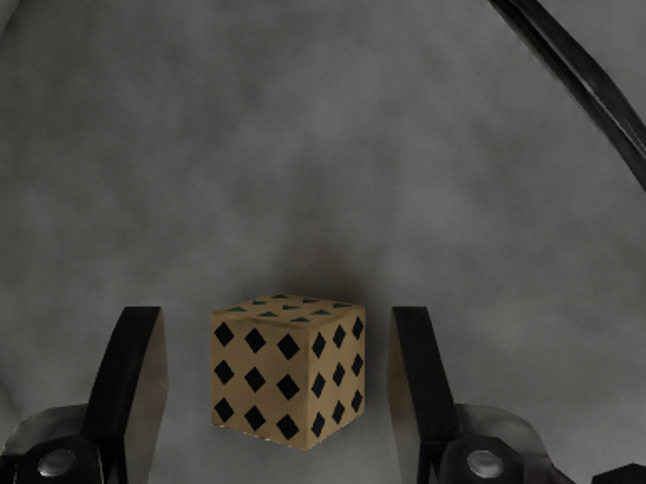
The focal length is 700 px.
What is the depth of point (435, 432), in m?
0.106
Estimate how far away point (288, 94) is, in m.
0.193
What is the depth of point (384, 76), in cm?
17.8
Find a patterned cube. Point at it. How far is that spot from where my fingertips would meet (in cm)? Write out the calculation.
Where the fingertips would meet: pixel (276, 340), depth: about 14.5 cm
Patterned cube: pixel (288, 391), depth: about 16.1 cm
Forward = object depth - fingertip depth = 16.1 - 14.5 = 1.6 cm
Right of the fingertips: about 0.3 cm
Down from the fingertips: about 1.5 cm
Straight-line distance = sqrt(forward^2 + right^2 + down^2) = sqrt(1.6^2 + 0.3^2 + 1.5^2) = 2.2 cm
